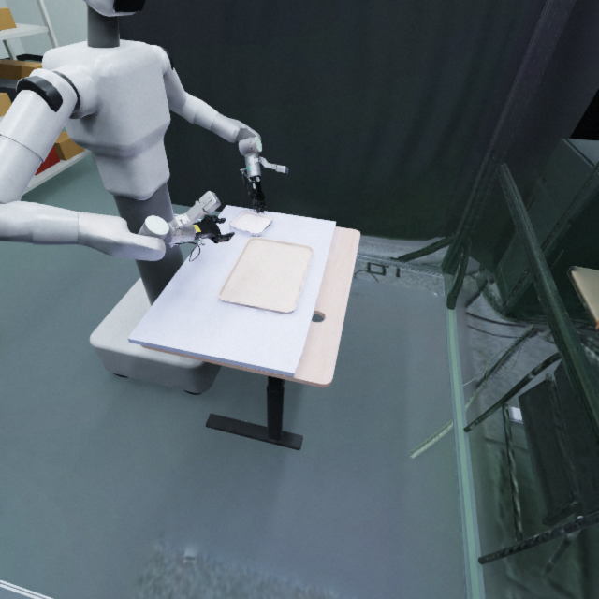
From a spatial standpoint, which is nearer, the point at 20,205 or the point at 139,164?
the point at 20,205

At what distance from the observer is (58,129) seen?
0.770 metres

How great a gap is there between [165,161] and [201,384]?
86.8 cm

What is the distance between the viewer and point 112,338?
146.7 centimetres

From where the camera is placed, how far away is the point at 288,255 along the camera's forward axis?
1342 millimetres

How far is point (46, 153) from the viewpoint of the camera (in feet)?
2.500

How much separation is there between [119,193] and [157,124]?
9.25 inches

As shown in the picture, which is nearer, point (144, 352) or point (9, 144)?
point (9, 144)

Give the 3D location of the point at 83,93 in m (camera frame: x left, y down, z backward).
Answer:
(0.487, -0.466, -0.802)

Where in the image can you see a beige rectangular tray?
[259,277]

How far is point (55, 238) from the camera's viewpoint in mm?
766

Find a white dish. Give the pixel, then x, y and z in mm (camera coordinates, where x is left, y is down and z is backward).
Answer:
(245,221), at (227, -329, -1495)

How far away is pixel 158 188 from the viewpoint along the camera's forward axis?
113.4cm

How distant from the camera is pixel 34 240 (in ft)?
2.451

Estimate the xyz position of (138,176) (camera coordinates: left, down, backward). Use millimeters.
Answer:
(471, -359, -1035)

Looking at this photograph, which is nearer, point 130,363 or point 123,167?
point 123,167

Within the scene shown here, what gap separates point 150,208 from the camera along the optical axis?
3.716 ft

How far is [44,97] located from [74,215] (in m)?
0.237

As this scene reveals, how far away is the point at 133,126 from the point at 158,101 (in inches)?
5.63
